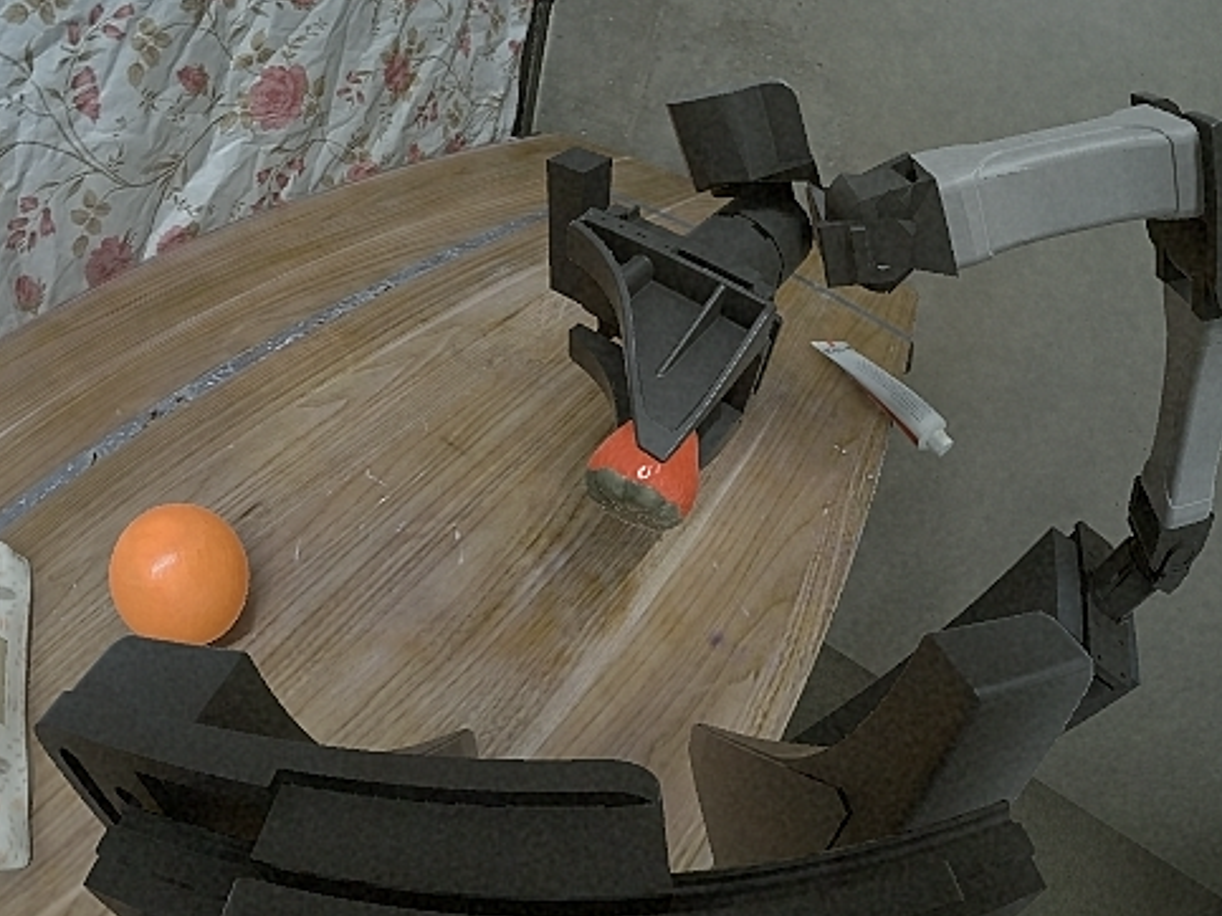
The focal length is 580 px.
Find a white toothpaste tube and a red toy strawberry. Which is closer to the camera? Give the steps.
White toothpaste tube: at (886, 396), depth ≈ 49.6 cm
Red toy strawberry: at (613, 479), depth ≈ 20.0 cm
Compare the depths: 20.0 < 49.6
Closer to the camera: red toy strawberry
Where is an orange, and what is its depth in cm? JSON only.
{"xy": [163, 568], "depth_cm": 22.1}
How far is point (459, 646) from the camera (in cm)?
29.5
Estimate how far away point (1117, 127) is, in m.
0.17
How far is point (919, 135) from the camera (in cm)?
65.7
